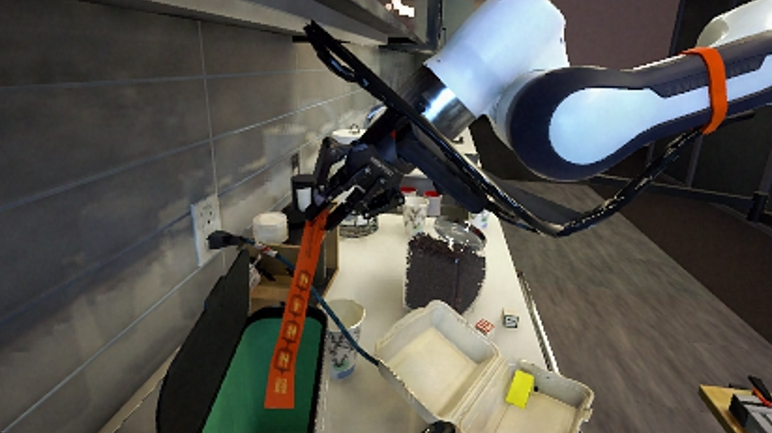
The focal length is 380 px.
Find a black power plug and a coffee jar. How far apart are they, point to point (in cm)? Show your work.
Black power plug: pixel (225, 240), depth ≈ 64.1 cm
Coffee jar: pixel (437, 272), depth ≈ 78.0 cm
Gap across the image ≈ 39.2 cm
Depth gap = 78.0 − 64.1 = 13.9 cm
Distance = √(gap across the image² + depth gap²) = √(39.2² + 13.9²) = 41.6 cm
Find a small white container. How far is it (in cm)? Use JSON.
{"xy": [267, 225], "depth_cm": 72.6}
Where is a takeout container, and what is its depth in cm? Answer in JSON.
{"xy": [476, 387], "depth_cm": 60.1}
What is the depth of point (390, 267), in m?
1.040
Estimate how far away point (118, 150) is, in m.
0.466
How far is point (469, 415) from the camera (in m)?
0.542
